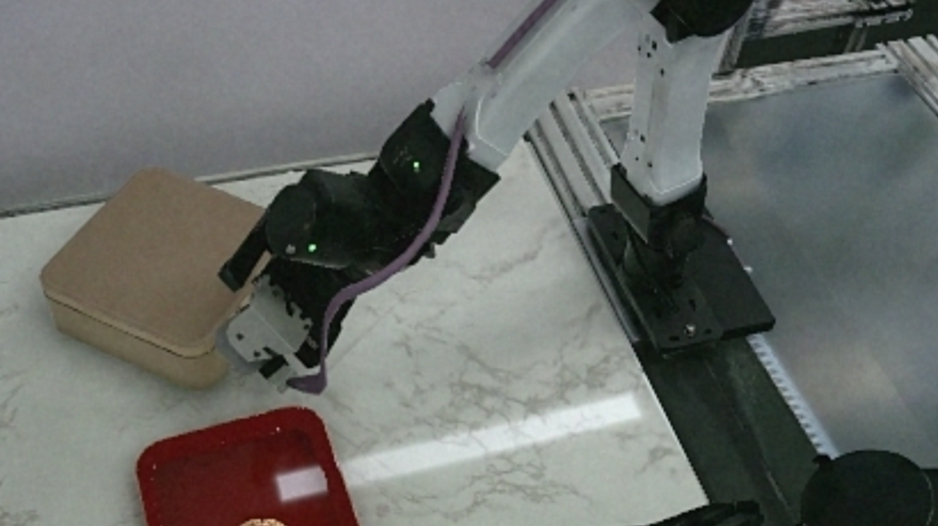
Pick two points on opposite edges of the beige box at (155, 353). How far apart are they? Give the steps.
Actual size ≈ 17.7 cm
Opposite edges: (52, 321), (223, 374)
Apparent size = √((223 - 52)² + (374 - 321)²) = 179 px
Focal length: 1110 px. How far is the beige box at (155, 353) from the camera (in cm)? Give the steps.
Depth = focal length × actual size / apparent size = 1110 × 17.7 / 179 = 109.8 cm
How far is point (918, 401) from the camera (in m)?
1.074
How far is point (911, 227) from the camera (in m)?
1.232
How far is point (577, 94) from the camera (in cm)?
135.4
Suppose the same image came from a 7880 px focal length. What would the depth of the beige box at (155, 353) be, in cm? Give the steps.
Depth = focal length × actual size / apparent size = 7880 × 17.7 / 179 = 779.2 cm
